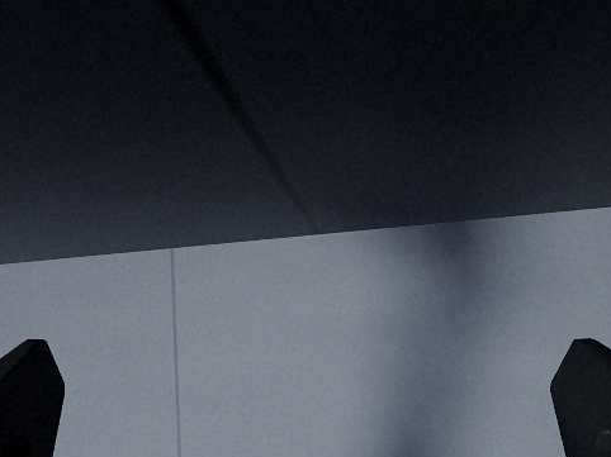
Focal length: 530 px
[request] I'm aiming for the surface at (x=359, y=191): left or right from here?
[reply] Pretty sure it's right.
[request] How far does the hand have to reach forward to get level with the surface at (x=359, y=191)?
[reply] It's 35.7 cm.
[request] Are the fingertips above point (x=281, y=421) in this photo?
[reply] Yes.
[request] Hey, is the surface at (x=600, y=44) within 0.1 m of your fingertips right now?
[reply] No
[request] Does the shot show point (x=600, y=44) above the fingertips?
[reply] Yes.
